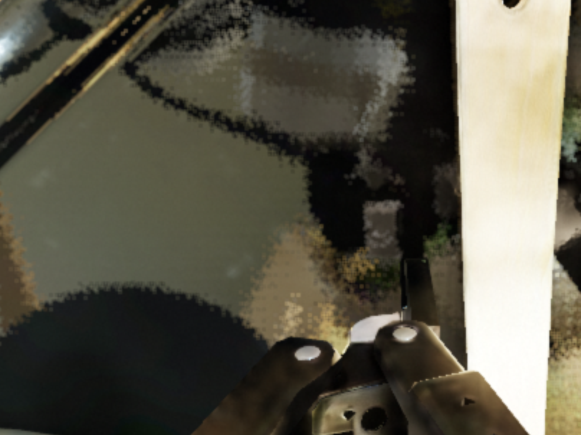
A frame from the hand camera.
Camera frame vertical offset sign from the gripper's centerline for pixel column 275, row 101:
up
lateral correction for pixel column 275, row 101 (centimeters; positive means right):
-6
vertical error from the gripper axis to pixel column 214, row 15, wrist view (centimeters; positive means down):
-7
